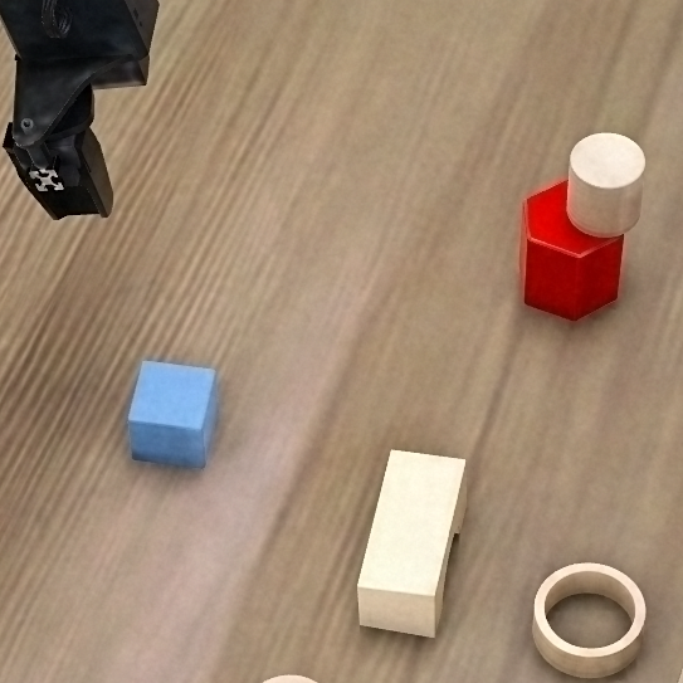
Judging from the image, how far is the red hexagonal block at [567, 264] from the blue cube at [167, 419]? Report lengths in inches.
~6.6in
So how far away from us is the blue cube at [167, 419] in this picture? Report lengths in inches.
~43.2in
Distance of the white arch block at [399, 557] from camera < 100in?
yes
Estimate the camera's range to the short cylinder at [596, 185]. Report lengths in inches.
~43.7in
